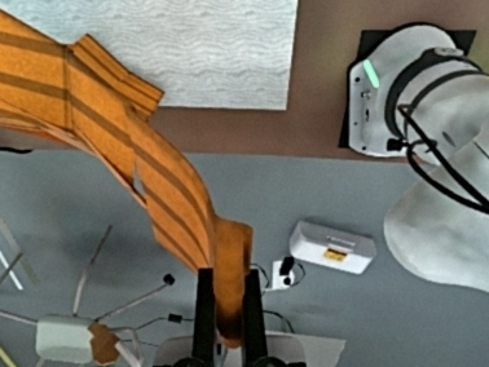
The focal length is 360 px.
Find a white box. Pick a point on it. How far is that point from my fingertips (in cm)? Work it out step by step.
Where the fingertips would meet: pixel (230, 285), depth ~ 14.1 cm
White box: pixel (325, 246), depth ~ 166.3 cm
Ahead = object depth - fingertip depth = 166.3 - 14.1 = 152.2 cm
Right of the fingertips ~ 47.1 cm
Down from the fingertips ~ 9.2 cm
Distance = sqrt(ahead**2 + right**2 + down**2) = sqrt(152.2**2 + 47.1**2 + 9.2**2) = 159.6 cm
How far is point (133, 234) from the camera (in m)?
1.893
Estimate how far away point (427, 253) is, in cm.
34.5
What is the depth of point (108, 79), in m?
0.531
